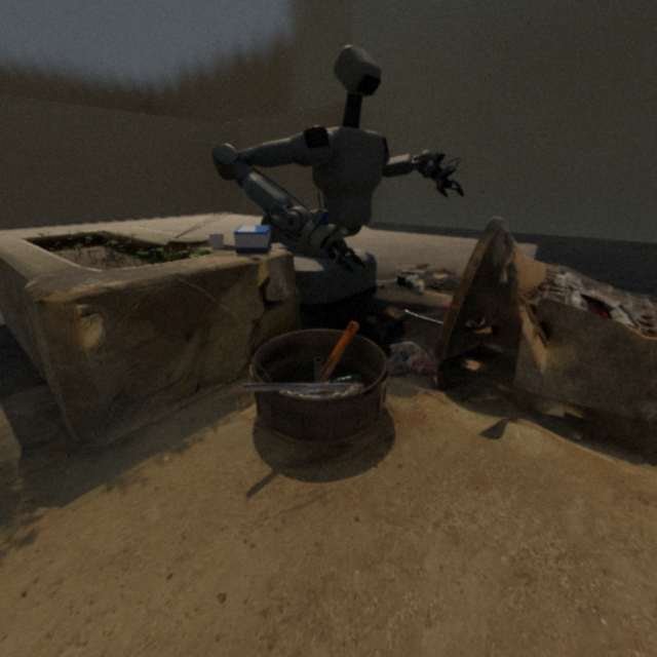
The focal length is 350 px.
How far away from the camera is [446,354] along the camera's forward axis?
119.4cm

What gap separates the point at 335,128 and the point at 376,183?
0.298 meters

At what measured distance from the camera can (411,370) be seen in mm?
1254

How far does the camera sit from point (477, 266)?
1002mm

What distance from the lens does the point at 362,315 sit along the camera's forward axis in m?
1.701

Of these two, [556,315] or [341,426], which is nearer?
[341,426]

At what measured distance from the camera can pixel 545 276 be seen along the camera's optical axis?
1.073m

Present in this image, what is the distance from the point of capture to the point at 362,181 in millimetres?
1498

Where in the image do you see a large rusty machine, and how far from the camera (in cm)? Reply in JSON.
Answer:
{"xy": [605, 325], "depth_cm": 90.7}

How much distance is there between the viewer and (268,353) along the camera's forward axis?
3.371 ft

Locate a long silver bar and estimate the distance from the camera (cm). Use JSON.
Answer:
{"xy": [271, 386], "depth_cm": 80.2}

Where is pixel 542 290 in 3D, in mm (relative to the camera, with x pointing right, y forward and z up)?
(618, 1024, 111)

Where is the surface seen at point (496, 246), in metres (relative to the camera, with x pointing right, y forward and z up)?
(0.486, 1.028, 0.236)

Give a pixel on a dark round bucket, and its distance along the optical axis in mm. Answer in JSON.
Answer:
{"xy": [301, 426], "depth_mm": 828}

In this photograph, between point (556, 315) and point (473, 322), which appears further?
point (473, 322)

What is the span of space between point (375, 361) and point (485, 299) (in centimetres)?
36.5

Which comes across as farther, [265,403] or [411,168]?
[411,168]

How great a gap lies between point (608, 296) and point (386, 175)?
4.109 ft

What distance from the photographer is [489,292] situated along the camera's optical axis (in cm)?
102.0

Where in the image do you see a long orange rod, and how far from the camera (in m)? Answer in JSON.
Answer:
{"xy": [323, 375], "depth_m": 1.008}

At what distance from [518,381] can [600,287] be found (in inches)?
14.56
